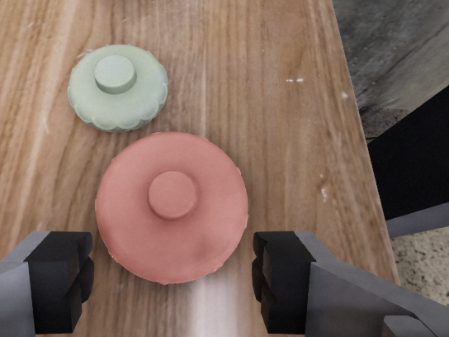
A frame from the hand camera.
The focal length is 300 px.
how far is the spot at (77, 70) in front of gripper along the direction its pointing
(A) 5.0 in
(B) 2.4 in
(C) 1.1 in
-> A
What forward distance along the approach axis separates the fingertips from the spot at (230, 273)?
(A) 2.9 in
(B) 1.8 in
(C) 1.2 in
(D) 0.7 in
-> A
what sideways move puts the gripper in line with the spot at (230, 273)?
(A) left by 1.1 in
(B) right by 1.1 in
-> B
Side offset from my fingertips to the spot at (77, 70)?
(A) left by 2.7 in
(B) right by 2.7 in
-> A
